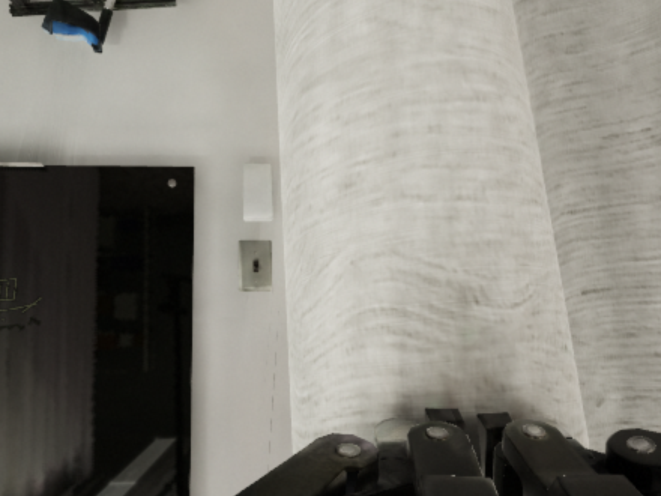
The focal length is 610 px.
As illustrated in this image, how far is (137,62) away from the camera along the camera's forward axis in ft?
4.475

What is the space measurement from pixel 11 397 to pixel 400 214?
122.2cm

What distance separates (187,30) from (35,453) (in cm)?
95.2

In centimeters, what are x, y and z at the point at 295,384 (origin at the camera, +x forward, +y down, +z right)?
(17.9, 4.0, -1.0)

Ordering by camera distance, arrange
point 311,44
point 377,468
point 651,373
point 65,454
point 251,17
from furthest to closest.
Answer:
point 251,17, point 65,454, point 651,373, point 311,44, point 377,468

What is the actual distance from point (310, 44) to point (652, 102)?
15.6cm

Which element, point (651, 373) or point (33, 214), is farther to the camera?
point (33, 214)

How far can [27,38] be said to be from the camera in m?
1.339

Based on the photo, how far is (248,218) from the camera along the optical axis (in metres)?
1.302

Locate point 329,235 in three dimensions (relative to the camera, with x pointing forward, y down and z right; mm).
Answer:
(162, -3, 0)

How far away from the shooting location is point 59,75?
1333 millimetres

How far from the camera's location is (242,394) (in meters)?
1.258

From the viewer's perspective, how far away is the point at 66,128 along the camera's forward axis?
51.65 inches

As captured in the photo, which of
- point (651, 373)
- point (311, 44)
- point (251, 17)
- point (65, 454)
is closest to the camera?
point (311, 44)

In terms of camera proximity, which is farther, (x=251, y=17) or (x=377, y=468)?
(x=251, y=17)

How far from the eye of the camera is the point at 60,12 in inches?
50.38

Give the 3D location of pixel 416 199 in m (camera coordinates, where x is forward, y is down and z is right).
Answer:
(0.149, -0.012, 0.021)

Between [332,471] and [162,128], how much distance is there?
1322 millimetres

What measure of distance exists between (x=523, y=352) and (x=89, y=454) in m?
1.190

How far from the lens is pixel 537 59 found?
26.0 cm

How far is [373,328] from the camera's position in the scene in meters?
0.148

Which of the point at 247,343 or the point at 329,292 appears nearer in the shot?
the point at 329,292

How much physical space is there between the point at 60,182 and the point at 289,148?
3.855 feet
